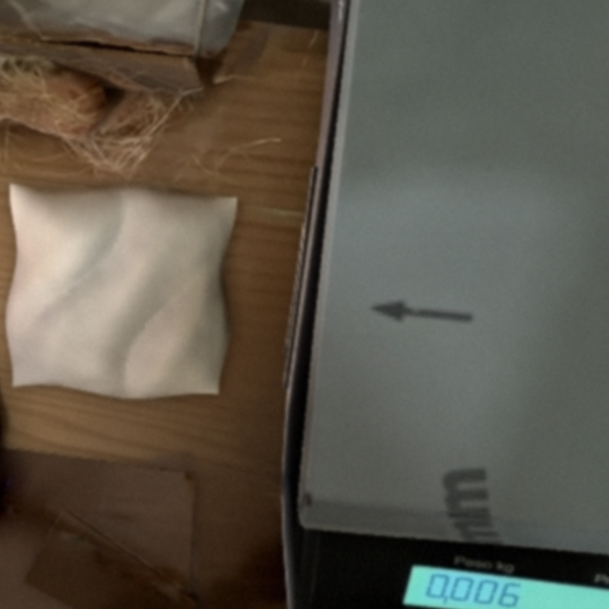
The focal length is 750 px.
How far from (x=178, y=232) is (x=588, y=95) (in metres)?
0.261

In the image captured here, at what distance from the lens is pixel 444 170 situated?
28.3cm

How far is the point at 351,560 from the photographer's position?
318mm

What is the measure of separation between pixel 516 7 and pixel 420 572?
0.741 ft

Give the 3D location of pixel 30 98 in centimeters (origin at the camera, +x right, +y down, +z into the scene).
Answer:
(-15.9, -11.9, 42.1)

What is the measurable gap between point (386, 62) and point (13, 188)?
0.284 meters

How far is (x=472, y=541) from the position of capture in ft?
0.977

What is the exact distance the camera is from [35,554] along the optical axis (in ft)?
1.558

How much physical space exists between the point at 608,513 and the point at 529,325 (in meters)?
0.075

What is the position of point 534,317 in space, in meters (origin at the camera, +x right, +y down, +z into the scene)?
(0.084, 0.005, 0.285)

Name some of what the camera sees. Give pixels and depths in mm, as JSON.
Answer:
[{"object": "white cloth", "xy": [151, 317], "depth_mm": 471}]

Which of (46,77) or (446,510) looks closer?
(446,510)

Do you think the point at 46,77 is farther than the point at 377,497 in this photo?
Yes

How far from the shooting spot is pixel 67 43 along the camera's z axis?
0.467 meters

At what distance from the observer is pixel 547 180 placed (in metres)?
0.285

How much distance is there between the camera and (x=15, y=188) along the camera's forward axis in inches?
18.35

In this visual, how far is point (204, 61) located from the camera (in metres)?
0.443

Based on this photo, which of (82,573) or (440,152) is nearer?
(440,152)
